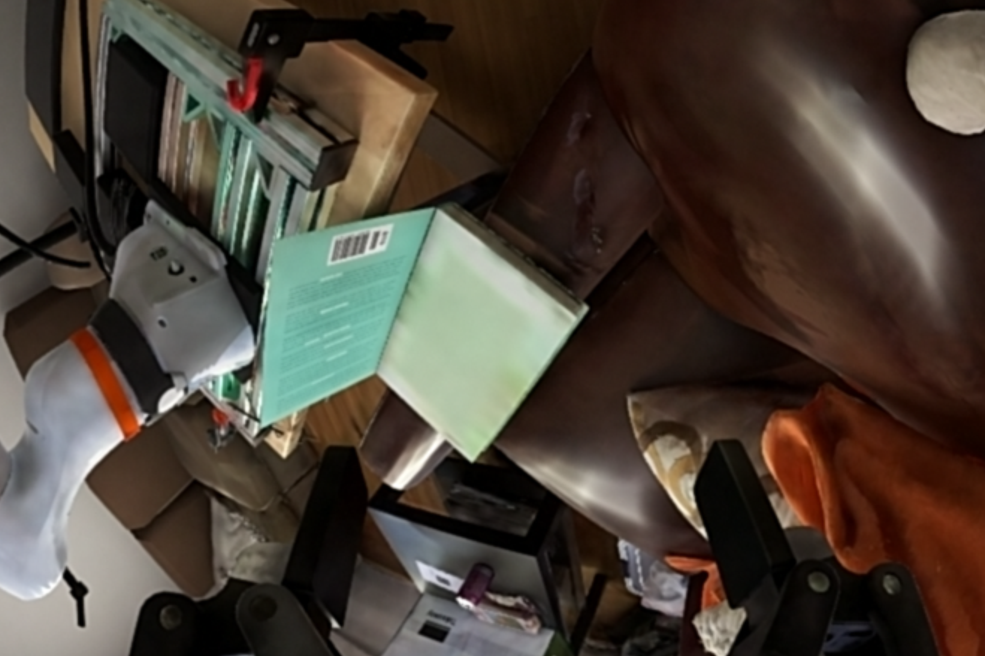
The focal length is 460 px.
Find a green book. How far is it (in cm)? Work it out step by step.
Pixel: (517, 317)
Edge pixels: (267, 300), (560, 348)
Size in the image = sqrt((560 - 267)^2 + (348 - 300)^2) = 297 px
Physical size ≈ 24.0 cm
Distance = focal length * physical size / size in the image = 460 * 24.0 / 297 = 37.2 cm
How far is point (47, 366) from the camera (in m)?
0.27
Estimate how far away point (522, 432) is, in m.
0.77
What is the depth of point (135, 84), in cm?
35.9
